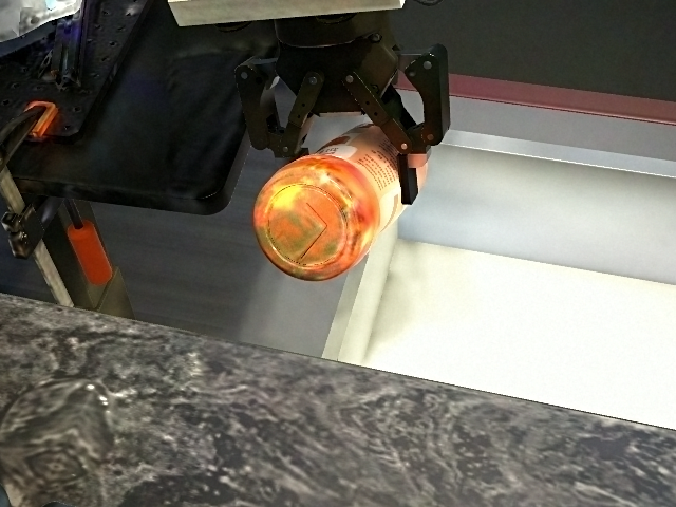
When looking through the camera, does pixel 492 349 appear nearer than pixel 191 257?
Yes

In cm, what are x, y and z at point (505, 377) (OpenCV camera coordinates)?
(14.7, 10.9, 76.2)

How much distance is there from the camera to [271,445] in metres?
0.532

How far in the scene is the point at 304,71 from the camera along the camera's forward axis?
56.9 cm

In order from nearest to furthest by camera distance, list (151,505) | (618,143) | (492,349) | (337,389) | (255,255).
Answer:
1. (151,505)
2. (337,389)
3. (492,349)
4. (255,255)
5. (618,143)

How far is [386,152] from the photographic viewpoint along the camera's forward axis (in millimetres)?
584

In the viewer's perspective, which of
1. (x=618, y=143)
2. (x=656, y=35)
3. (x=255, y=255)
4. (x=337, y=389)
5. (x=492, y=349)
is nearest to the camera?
(x=337, y=389)

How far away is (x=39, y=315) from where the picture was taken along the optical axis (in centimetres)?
60.1

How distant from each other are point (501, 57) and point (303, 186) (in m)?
1.655

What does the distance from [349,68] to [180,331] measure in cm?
20.9

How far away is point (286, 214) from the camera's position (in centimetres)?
52.1

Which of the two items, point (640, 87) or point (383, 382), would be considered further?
point (640, 87)

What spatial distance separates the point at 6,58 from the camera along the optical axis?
0.904 m

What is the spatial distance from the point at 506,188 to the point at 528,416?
0.283 m

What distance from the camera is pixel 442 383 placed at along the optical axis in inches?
21.74

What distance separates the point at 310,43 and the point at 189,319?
1.167 m

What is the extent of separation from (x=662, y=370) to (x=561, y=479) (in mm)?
294

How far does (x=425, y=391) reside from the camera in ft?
1.803

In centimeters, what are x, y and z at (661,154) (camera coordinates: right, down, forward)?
(68.5, -20.9, 183.8)

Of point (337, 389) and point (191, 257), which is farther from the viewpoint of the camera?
point (191, 257)

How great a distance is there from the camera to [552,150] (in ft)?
2.400

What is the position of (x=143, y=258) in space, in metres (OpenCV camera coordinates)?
(-0.391, 0.009, 1.737)

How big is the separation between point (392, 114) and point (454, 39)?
1.624m
